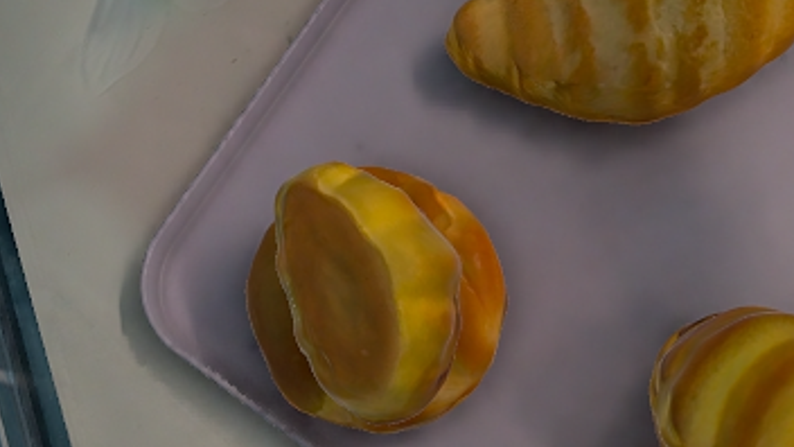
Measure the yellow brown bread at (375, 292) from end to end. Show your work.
True size: about 9.7 cm
Endpoints: (341, 162), (410, 419)
Apparent size = sqrt((410 - 341)^2 + (419 - 162)^2) = 266 px
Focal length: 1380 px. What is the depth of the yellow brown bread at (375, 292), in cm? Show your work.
Depth = focal length * true size / apparent size = 1380 * 9.7 / 266 = 50.3 cm
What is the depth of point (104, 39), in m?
0.59
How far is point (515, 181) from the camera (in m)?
0.55
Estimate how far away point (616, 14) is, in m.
0.50
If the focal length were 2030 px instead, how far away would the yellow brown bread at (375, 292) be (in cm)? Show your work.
Depth = focal length * true size / apparent size = 2030 * 9.7 / 266 = 74.0 cm
